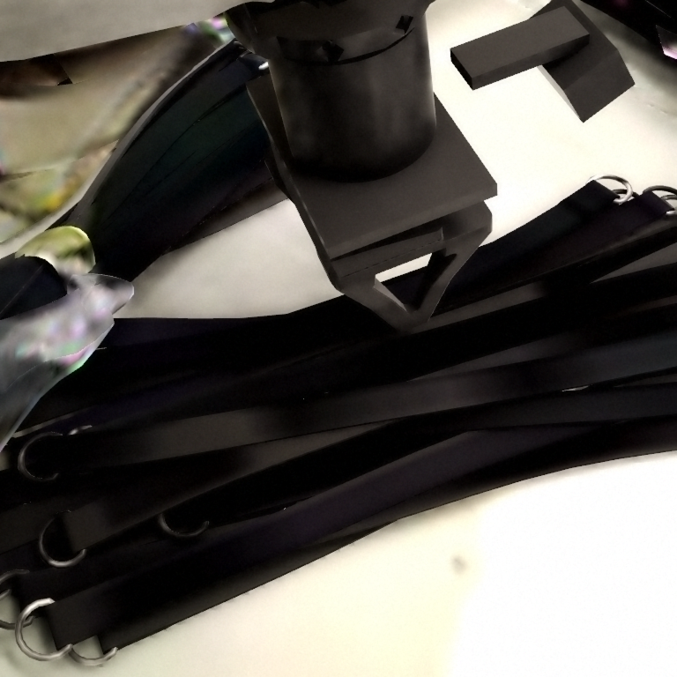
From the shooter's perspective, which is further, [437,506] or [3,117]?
[3,117]

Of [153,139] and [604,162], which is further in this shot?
[604,162]

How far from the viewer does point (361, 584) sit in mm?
390

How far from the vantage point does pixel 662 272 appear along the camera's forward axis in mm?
468

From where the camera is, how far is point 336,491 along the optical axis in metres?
0.401

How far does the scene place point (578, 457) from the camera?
0.413 metres

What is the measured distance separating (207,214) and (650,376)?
230mm

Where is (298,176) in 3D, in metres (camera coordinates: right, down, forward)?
(-0.015, -0.060, 0.369)

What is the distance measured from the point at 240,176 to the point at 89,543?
0.683 feet

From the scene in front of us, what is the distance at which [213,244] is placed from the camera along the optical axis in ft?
1.670

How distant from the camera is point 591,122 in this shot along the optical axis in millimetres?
560

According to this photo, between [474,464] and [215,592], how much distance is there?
11.7 cm

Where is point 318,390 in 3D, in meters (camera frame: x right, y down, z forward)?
(-0.009, 0.022, 0.427)

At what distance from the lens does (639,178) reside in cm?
53.0

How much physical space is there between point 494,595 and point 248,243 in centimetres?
22.1

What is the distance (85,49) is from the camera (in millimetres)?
581

